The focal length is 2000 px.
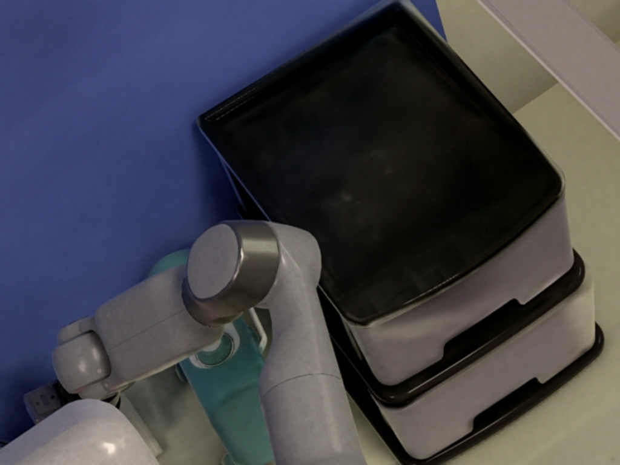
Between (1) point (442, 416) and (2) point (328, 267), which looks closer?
(2) point (328, 267)

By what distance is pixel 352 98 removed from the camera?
2.446 metres

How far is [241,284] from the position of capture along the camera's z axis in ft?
6.790

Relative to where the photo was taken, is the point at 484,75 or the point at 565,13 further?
the point at 484,75

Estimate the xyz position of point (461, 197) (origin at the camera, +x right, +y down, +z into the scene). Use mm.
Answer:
(177, -41, 2331)

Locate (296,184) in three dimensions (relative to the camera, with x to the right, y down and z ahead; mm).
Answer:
(-16, -58, 2391)

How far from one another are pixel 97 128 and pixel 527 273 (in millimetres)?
546

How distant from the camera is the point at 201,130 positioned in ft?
8.089

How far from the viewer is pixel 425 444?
2533 mm

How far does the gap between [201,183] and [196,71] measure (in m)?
0.202

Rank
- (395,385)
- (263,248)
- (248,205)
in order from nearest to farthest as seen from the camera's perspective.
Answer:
(263,248), (395,385), (248,205)

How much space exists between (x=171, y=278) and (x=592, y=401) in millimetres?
670

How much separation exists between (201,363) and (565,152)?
649mm

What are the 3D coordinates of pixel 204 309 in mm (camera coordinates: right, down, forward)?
(-113, 82, 2145)

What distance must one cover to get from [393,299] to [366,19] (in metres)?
0.408

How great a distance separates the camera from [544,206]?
2.298 metres

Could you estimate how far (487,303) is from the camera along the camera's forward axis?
7.826 ft

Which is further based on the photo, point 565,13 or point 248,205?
point 248,205

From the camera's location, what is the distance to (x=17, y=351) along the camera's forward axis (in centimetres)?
261.0

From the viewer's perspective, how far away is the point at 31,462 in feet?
5.265

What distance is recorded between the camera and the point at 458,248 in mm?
2296

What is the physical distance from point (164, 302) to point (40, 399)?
30.1cm

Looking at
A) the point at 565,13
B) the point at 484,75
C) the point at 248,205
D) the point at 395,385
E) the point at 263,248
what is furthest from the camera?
the point at 484,75
